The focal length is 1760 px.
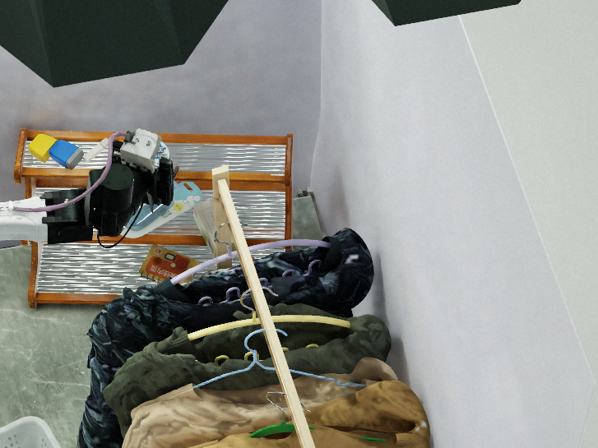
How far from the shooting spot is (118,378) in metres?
2.675

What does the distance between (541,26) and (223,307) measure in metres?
2.194

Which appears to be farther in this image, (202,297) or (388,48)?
(202,297)

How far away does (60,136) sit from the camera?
3137mm

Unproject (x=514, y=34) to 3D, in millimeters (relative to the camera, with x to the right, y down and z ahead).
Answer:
(578, -507, 4715)

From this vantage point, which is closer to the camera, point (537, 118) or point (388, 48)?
point (388, 48)

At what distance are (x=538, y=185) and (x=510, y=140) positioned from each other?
15.6cm

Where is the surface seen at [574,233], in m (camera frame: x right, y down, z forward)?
(0.676, 0.024, 4.314)

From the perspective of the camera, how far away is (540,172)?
443.1 centimetres

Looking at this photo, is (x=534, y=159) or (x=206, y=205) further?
(x=534, y=159)

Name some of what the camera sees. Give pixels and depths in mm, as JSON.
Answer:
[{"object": "yellow hanger", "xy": [231, 325], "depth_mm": 2672}, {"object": "wooden clothes rack", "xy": [219, 175], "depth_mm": 2690}, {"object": "grey plastic basket", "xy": [31, 445], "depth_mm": 3031}, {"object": "blue hanger", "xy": [248, 336], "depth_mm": 2568}, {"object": "yellow block", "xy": [39, 147], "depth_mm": 3097}, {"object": "blue block", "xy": [72, 156], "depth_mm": 3085}]

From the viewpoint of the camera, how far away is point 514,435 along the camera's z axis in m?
2.113

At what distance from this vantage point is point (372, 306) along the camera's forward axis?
302.6 centimetres

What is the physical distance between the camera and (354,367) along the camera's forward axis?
107.29 inches

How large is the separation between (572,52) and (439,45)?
2587mm

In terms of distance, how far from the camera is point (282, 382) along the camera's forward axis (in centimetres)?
251.4

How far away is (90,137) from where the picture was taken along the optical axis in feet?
10.284

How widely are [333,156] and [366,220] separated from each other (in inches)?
12.32
